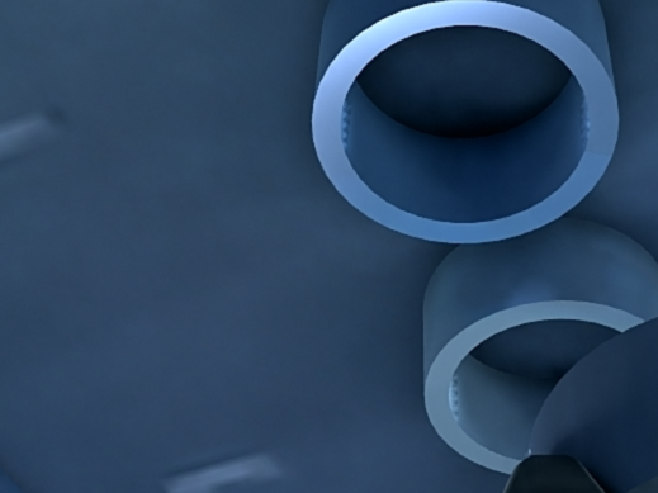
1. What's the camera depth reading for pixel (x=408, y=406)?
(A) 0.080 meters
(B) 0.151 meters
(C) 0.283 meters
B
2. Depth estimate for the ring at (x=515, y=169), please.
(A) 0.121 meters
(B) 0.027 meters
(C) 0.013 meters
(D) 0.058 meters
A
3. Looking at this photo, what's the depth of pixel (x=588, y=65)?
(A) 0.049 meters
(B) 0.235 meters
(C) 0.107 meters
C
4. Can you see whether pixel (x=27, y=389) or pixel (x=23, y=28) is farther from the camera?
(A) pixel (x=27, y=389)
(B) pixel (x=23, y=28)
A
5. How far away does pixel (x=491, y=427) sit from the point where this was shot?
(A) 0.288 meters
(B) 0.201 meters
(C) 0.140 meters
C
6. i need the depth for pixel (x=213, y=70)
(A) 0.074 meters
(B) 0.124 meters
B
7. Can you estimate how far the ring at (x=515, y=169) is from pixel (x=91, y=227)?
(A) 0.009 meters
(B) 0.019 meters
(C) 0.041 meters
C
